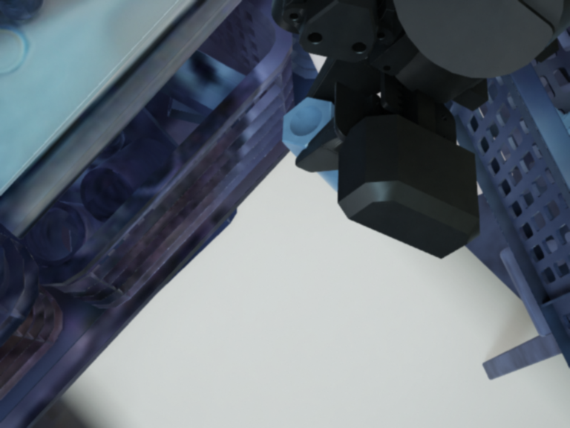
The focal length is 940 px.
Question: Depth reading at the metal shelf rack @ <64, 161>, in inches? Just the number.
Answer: 24.4

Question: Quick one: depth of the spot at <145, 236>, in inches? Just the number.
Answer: 35.1

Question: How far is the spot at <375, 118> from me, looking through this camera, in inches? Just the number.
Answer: 15.2

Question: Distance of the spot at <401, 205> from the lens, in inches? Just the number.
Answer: 14.7

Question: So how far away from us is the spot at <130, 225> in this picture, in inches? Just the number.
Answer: 31.3

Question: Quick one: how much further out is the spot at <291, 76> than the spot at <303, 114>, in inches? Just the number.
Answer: 16.8

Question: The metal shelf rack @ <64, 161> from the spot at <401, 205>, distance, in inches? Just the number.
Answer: 12.4

